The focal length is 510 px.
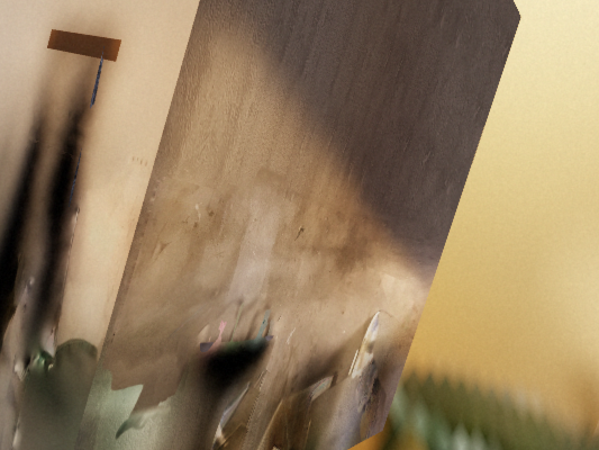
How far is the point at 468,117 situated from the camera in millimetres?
3063

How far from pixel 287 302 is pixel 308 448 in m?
1.029

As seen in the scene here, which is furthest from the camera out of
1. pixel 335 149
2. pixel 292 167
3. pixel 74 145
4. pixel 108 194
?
pixel 335 149

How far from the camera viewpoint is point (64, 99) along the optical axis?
5.682 feet

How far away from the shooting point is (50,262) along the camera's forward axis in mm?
1681

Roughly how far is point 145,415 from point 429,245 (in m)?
2.080

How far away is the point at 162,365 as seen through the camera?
5.394ft

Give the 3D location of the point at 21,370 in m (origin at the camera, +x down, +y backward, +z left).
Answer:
(0.483, -1.708, 0.921)

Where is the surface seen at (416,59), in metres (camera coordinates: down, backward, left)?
(-0.765, -2.356, -0.540)

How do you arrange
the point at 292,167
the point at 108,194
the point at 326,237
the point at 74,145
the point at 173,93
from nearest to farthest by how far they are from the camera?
1. the point at 173,93
2. the point at 108,194
3. the point at 74,145
4. the point at 292,167
5. the point at 326,237

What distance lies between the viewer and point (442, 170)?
2990 millimetres

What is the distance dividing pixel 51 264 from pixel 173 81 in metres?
0.744

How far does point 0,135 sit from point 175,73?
96.4 centimetres

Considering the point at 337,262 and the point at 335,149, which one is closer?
the point at 335,149

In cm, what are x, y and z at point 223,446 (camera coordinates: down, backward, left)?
(88.4, -205.0, 30.5)

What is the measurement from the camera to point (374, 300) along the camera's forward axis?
278.6 cm

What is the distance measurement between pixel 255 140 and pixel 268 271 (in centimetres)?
52.7

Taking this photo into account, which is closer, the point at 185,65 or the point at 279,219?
the point at 185,65

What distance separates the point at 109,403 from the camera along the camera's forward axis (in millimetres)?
1518

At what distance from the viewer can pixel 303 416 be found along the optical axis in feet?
8.302

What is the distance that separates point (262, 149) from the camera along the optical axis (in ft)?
5.621

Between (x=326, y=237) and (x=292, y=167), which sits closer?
(x=292, y=167)

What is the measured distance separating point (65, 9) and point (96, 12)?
0.192 m
